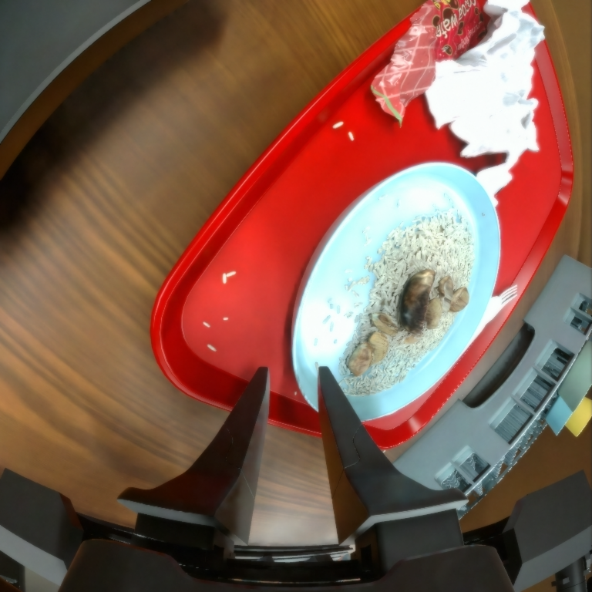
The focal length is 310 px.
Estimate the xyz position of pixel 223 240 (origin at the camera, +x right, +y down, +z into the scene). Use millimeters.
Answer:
(-32, -25, 132)

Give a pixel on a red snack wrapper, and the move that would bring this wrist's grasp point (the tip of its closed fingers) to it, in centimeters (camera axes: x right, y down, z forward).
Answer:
[447,20], offset (8.6, -18.9, -2.3)

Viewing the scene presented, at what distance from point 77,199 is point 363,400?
0.224 metres

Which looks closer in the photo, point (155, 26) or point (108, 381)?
point (155, 26)

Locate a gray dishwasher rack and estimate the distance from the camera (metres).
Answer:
(507,395), 0.319 metres

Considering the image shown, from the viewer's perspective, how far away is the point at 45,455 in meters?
0.136

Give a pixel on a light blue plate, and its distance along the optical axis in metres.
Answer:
[418, 179], 0.161 metres

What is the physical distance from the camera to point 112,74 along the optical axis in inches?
3.34

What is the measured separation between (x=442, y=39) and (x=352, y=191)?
112 millimetres

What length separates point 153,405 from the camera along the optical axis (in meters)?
0.159

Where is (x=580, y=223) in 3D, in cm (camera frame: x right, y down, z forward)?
(51.8, -13.3, 37.5)

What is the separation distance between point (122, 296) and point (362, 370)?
0.151 meters

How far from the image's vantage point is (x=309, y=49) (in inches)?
4.44

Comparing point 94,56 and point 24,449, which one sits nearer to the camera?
point 94,56

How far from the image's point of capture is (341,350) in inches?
7.64

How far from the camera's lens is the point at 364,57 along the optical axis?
10.6 centimetres

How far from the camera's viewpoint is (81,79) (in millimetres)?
72

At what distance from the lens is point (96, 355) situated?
0.132 meters

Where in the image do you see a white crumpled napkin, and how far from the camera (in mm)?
[463, 102], 137 mm

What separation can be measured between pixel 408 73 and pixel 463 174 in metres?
0.069

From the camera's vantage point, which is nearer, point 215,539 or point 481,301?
point 215,539
